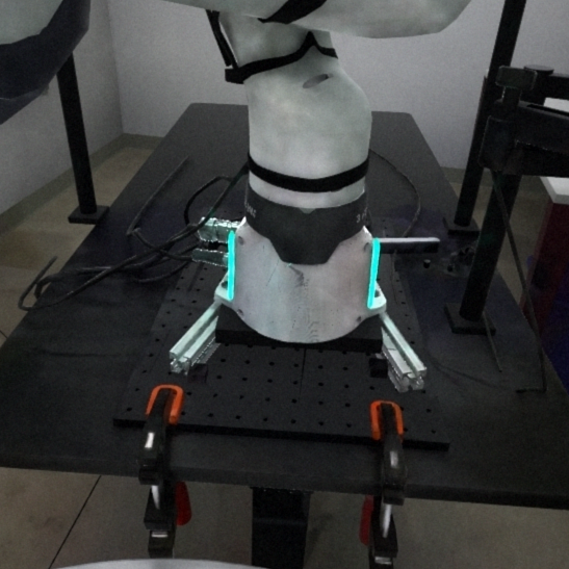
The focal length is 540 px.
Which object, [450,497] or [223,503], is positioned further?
[223,503]

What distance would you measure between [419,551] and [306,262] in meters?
1.064

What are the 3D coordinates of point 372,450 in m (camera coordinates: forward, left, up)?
(0.486, -0.079, -0.148)

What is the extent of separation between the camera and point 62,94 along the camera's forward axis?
725 mm

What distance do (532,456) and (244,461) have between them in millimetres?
256

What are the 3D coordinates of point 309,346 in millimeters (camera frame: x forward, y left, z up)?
(553, -25, -63)

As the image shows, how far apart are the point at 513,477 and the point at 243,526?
990 mm

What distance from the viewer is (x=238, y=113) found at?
1.392 m

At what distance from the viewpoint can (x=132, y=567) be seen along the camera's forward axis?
1.599ft

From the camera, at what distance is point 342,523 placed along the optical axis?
1.337 m

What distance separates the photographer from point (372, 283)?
551 millimetres

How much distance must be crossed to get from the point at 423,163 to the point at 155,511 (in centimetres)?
89.1

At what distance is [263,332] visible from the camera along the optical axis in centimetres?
54.1

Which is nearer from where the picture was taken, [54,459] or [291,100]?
[291,100]

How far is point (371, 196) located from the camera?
969 millimetres

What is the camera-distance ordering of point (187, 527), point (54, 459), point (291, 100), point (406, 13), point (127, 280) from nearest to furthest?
point (406, 13)
point (291, 100)
point (54, 459)
point (127, 280)
point (187, 527)

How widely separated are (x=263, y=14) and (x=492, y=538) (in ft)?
4.447

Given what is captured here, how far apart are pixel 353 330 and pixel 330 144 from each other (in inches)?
7.90

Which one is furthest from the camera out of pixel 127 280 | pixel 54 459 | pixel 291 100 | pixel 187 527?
pixel 187 527

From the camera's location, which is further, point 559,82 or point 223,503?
point 223,503

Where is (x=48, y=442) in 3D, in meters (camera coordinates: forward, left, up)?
(0.477, 0.209, -0.140)

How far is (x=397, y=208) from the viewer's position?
92.8 centimetres

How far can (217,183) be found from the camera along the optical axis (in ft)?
3.251
